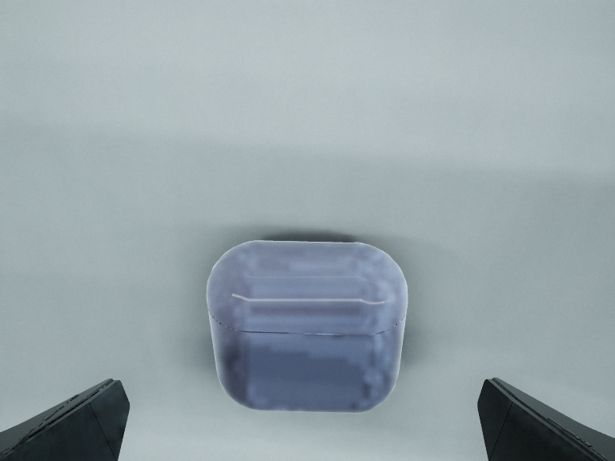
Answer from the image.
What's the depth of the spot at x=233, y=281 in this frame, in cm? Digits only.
12.6
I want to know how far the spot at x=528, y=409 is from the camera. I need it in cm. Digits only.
11.6
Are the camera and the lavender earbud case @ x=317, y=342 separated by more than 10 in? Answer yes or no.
No
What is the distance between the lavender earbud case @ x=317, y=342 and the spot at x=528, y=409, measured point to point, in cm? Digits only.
4.4
